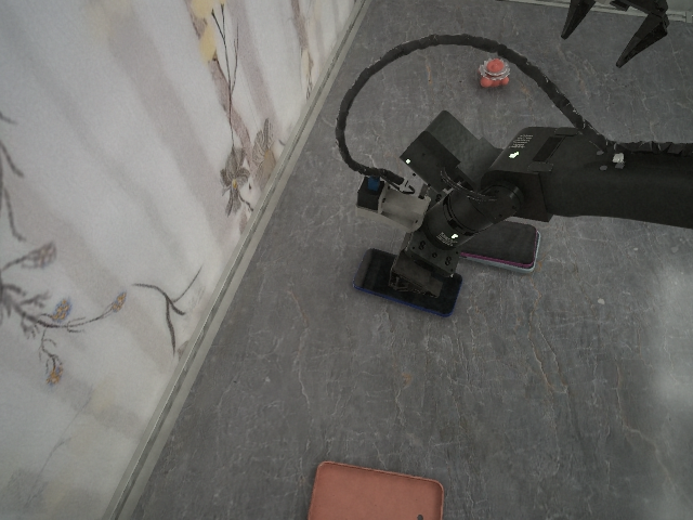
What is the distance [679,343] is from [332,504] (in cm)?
48.8

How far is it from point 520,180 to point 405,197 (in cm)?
17.9

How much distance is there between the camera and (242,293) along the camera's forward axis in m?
0.76

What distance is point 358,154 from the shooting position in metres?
0.88

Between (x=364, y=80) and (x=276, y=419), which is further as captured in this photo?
(x=276, y=419)

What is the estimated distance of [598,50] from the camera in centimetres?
97.5

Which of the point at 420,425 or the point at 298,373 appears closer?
the point at 420,425

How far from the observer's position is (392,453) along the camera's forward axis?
0.63 metres

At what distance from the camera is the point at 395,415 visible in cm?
65.7

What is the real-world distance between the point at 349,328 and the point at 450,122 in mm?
321

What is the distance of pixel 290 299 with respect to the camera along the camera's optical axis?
2.465 feet

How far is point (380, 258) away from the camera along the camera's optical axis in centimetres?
76.7

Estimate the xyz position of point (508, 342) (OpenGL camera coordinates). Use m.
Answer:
(0.216, -0.111, -0.695)

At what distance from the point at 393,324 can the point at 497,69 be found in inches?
19.81

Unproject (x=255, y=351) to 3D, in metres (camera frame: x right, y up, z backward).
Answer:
(-0.125, -0.125, -0.714)

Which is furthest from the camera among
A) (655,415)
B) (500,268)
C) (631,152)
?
(500,268)

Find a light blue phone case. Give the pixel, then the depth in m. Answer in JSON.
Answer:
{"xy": [488, 262], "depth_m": 0.751}

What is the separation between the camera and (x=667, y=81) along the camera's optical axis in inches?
36.27
